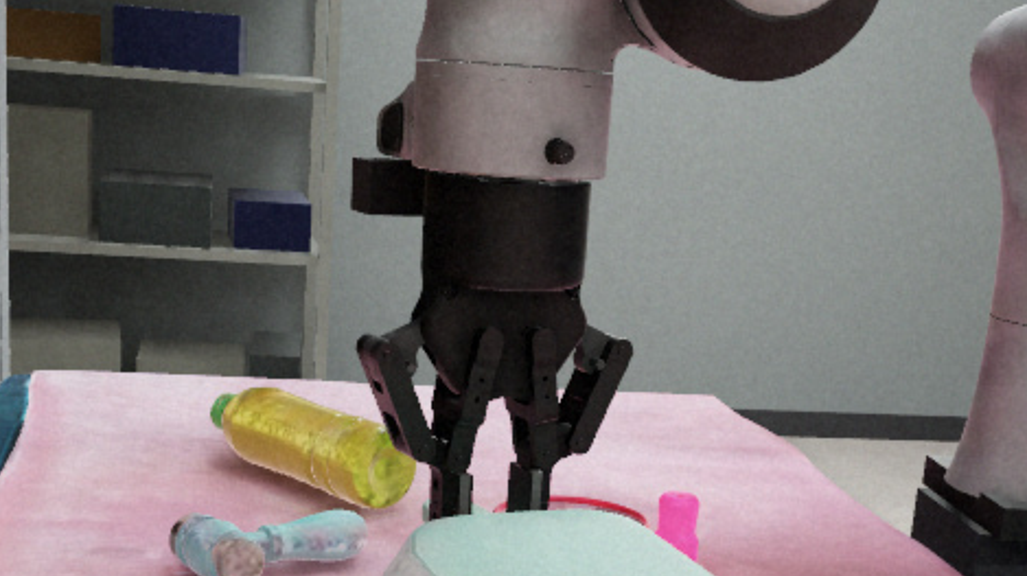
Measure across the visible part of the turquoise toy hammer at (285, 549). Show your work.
Real size: about 12.4 cm
Edge pixels: (170, 551), (363, 548)
Apparent size = sqrt((363 - 170)^2 + (551 - 548)^2) = 193 px
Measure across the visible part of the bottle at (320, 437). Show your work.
Real size: about 5.8 cm
Edge pixels: (303, 481), (332, 409)
Apparent size = sqrt((332 - 303)^2 + (481 - 409)^2) = 78 px
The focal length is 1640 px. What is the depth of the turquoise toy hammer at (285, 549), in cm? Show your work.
Depth = focal length * real size / apparent size = 1640 * 12.4 / 193 = 105.4 cm
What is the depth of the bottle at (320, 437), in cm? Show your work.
Depth = focal length * real size / apparent size = 1640 * 5.8 / 78 = 121.9 cm
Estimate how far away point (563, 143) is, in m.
0.691
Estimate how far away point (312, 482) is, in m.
1.216
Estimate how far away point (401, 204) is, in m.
0.775
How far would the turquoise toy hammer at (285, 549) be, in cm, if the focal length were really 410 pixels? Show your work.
Depth = focal length * real size / apparent size = 410 * 12.4 / 193 = 26.3 cm
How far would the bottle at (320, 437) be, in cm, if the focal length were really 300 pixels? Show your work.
Depth = focal length * real size / apparent size = 300 * 5.8 / 78 = 22.3 cm
